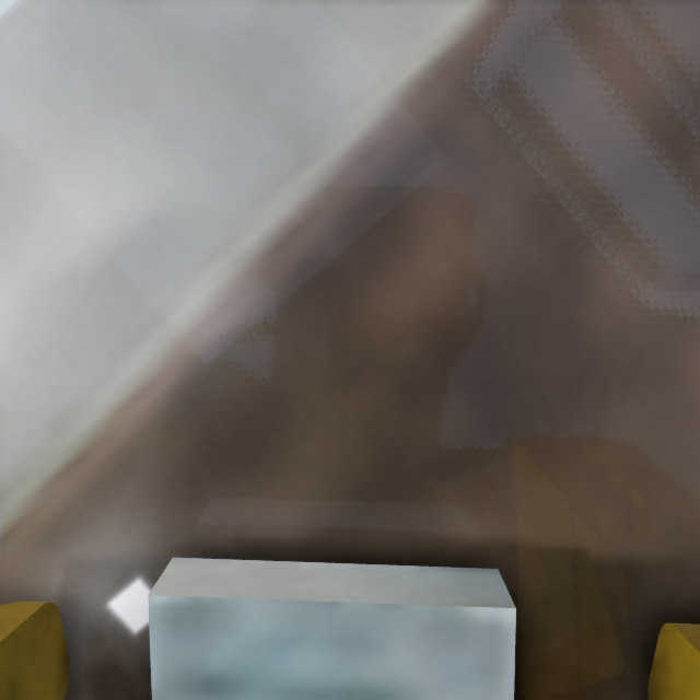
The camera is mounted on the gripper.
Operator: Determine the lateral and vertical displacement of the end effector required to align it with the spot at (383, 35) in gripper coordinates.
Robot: Right 0.2 cm / up 7.1 cm
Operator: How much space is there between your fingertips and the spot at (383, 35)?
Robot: 7.7 cm
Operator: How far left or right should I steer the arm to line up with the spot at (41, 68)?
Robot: Left 4.1 cm
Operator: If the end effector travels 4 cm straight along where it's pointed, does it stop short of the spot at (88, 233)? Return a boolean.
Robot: False
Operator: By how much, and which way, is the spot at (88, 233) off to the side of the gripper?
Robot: Left 3.6 cm
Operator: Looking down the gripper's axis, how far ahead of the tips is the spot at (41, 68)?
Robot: 2.6 cm
